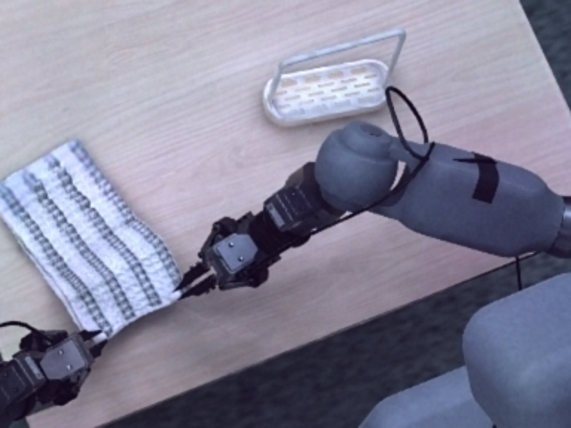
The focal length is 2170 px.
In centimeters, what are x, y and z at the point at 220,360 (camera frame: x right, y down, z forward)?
(-8.0, 18.2, 269.3)

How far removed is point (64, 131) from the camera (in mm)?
2750

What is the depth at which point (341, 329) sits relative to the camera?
8.923ft

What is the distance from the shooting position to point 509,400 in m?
1.90

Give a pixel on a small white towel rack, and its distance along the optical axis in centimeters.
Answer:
(290, 94), 278.1 centimeters

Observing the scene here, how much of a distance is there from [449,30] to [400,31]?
22.2 cm

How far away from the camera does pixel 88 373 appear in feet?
8.38

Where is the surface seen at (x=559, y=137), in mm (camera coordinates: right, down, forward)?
(356, -99, 2818)

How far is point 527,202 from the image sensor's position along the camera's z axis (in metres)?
2.51

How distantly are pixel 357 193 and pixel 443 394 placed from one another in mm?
386

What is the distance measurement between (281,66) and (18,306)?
17.45 inches

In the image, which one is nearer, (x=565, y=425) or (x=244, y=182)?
(x=565, y=425)

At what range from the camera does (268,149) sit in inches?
109.13

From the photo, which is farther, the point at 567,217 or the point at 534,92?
the point at 534,92

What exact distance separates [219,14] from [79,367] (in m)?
0.57

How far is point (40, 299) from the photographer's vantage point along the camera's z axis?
2689 mm

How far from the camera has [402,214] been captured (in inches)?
99.18

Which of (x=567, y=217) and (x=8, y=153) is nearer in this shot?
(x=567, y=217)
